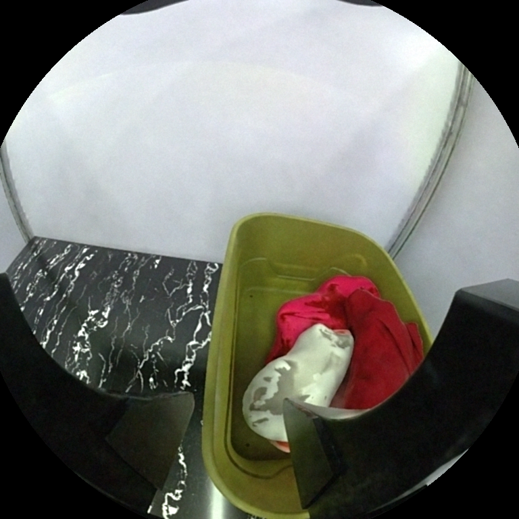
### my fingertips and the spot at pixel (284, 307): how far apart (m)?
The gap from the gripper tips to the spot at pixel (284, 307) is around 0.195 metres.

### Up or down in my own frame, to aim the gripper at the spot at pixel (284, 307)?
In the end effector's frame, the vertical direction toward the spot at pixel (284, 307) is down.

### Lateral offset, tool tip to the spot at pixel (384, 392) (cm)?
Laterally, the spot at pixel (384, 392) lies away from the gripper tips by 11.7 centimetres right.

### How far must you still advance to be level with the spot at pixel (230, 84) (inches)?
Only counting the approach direction, the spot at pixel (230, 84) is forward of the fingertip plane by 7.0 inches.

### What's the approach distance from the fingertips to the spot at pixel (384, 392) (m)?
Measured along the approach axis, the fingertips are short of the spot at pixel (384, 392) by 0.016 metres.

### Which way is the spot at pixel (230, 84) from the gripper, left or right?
In the photo, the spot at pixel (230, 84) is found to the left of the gripper.

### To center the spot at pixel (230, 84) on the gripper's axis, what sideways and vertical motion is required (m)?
To line the gripper up with the spot at pixel (230, 84) in its own frame, it should move 0.033 metres left and 0.334 metres up.

